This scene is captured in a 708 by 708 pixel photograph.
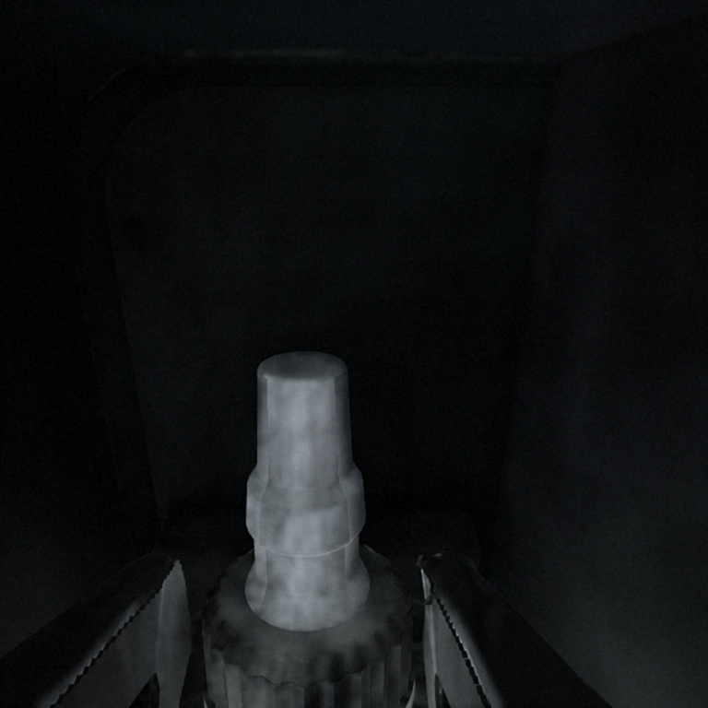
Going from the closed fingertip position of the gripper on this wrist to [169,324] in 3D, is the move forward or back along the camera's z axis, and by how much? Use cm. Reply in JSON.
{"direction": "forward", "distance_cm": 2.1}

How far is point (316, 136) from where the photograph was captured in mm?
86

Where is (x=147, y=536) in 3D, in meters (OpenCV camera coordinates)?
(-0.039, 0.035, 0.115)

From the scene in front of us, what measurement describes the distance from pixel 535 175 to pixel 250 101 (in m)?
0.04

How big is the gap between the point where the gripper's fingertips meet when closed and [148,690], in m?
0.02

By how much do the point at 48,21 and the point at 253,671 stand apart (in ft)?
0.22

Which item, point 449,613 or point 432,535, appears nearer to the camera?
point 449,613

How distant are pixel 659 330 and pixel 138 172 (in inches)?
2.83

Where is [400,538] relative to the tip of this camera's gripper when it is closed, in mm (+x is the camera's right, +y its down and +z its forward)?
(14, 3, 29)

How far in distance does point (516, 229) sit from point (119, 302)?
6.3 centimetres

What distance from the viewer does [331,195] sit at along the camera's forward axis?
0.09 metres

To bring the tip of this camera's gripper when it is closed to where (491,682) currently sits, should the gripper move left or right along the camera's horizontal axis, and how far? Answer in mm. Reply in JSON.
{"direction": "right", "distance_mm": 16}

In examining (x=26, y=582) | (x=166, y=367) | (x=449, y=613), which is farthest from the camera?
(x=166, y=367)

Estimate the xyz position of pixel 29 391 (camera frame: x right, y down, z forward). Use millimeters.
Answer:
(-42, 5, 79)

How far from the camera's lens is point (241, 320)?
0.10 meters

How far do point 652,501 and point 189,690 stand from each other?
62 millimetres

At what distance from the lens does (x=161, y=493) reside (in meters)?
0.11

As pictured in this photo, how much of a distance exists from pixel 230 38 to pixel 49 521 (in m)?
0.07

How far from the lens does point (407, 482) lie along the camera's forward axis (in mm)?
113

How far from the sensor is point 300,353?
6.7 cm

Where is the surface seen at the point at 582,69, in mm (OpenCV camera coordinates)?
(29, -36, 76)

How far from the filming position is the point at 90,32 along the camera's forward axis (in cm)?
6.0

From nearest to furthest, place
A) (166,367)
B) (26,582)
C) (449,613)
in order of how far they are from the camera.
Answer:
1. (449,613)
2. (26,582)
3. (166,367)

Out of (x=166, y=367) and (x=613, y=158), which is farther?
(x=166, y=367)

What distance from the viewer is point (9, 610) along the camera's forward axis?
0.08m

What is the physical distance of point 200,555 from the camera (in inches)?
4.10

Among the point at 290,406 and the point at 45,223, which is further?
the point at 45,223
